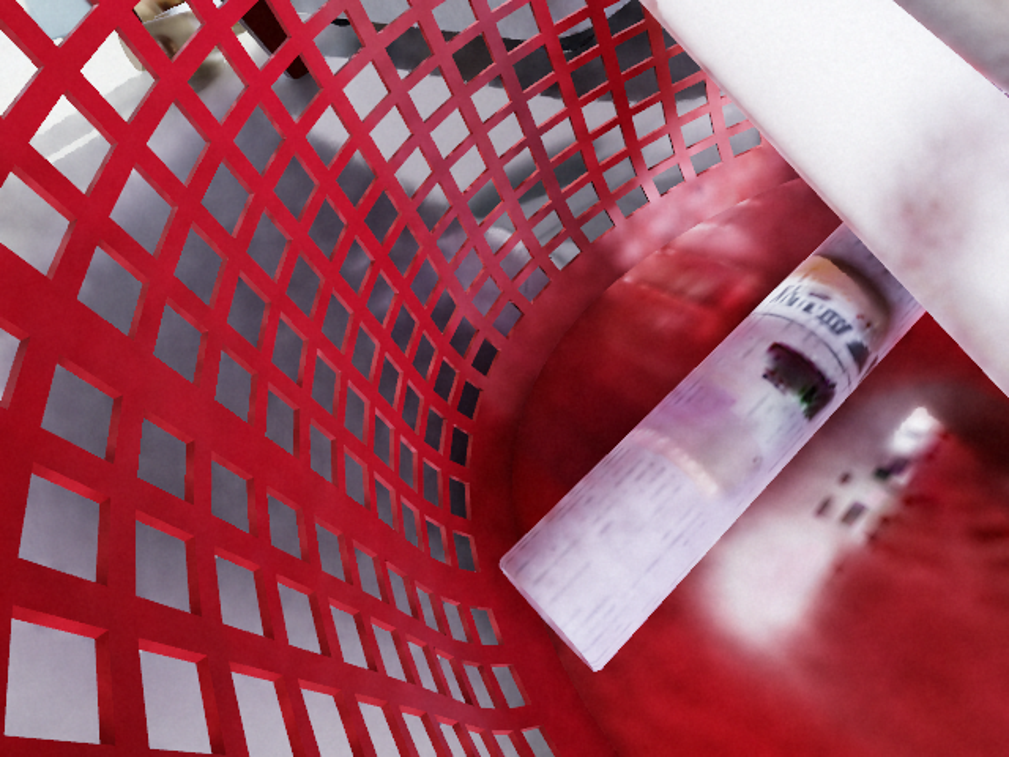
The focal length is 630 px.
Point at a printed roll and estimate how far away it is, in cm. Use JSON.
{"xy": [680, 503], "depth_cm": 21.2}
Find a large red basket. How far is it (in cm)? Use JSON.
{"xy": [877, 573], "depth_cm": 22.6}
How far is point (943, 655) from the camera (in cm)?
20.5
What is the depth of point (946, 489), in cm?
23.6
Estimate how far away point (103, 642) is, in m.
0.087
